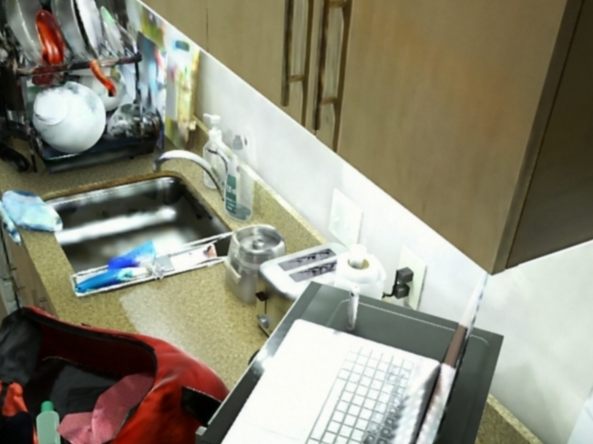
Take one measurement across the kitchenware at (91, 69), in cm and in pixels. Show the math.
Real span ≈ 48.8 cm
Edges: (87, 164), (95, 3)
Span in the image = √((95 - 87)² + (164 - 3)²) = 161 px
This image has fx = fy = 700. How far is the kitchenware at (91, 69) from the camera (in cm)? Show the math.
Depth = focal length × real span / span in the image = 700 × 48.8 / 161 = 212.2 cm
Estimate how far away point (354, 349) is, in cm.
109.7
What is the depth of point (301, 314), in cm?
119.7
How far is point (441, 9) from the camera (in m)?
0.744
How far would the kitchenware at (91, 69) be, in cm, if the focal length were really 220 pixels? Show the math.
Depth = focal length × real span / span in the image = 220 × 48.8 / 161 = 66.7 cm
